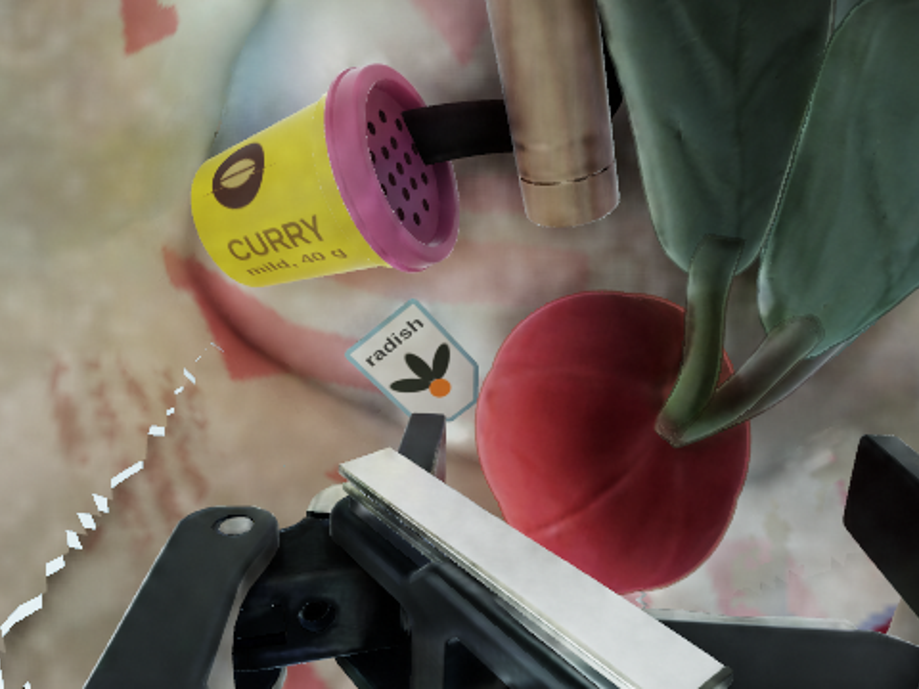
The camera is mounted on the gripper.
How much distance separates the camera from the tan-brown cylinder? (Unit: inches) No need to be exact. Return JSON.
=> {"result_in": 7}
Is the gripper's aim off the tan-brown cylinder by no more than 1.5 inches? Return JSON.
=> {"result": false}
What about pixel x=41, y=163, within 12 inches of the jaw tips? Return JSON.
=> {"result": true}
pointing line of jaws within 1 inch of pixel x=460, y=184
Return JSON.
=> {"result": false}
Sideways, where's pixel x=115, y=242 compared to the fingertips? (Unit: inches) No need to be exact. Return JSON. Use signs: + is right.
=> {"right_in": -5}
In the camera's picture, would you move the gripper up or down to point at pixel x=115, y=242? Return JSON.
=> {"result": "up"}
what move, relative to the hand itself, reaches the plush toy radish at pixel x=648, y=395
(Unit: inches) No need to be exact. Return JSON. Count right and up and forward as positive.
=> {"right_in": 0, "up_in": 0, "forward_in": 1}
